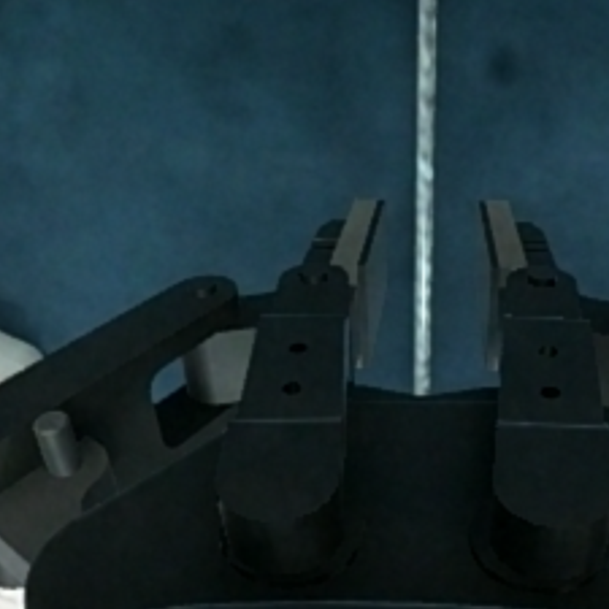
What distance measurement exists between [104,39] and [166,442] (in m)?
0.12

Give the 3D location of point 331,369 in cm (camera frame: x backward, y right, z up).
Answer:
(-8.7, 0.3, -0.8)

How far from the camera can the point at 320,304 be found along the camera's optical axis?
0.11m

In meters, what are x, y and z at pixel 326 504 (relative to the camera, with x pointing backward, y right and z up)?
(-0.064, 0.002, -0.018)

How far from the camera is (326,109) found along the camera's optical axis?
0.18m

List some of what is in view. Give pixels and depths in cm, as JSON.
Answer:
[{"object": "thin stick", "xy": [426, 25], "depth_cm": 16.0}]

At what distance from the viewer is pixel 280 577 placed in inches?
2.57

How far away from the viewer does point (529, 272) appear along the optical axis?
0.373 feet

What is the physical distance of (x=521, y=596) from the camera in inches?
2.40

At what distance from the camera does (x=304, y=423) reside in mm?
75

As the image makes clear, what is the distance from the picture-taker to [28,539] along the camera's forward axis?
8.0cm

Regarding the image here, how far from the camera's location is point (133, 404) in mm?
104

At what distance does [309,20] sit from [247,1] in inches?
0.67

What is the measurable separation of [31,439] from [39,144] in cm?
13.5

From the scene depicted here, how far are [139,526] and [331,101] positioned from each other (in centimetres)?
13.2
